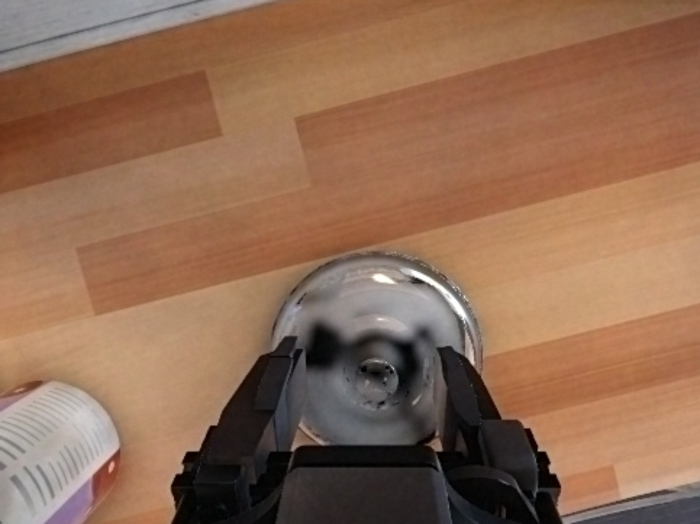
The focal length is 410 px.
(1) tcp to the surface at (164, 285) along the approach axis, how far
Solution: about 0.032 metres
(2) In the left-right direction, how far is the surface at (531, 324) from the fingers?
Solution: right by 0.068 metres
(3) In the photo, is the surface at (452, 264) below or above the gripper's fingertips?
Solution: above
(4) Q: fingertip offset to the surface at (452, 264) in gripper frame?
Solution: right by 0.035 metres; up by 0.023 metres; forward by 0.034 metres
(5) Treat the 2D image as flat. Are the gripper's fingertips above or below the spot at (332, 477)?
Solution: above
